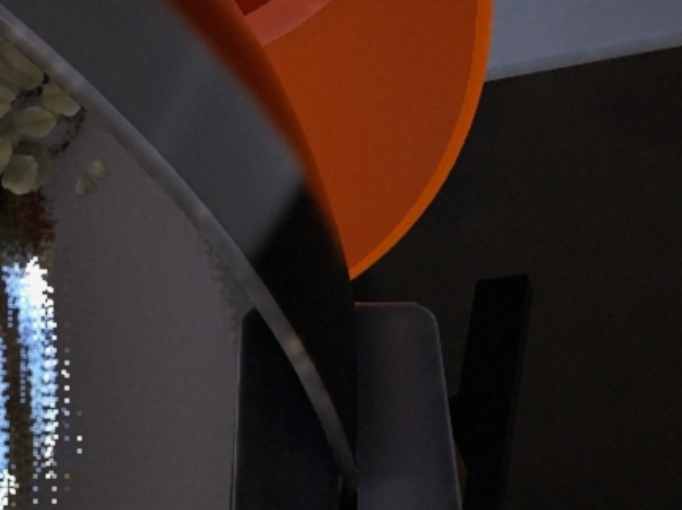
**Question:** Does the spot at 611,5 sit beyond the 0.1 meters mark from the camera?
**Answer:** yes

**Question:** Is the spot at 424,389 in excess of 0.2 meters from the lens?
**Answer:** no

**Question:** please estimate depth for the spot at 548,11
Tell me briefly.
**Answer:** Around 0.182 meters.

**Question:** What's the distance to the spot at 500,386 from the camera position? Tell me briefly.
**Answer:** 0.650 meters from the camera.

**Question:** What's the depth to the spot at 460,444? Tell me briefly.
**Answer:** 0.629 meters, roughly.

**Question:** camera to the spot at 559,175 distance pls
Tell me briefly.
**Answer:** Depth: 1.381 meters.

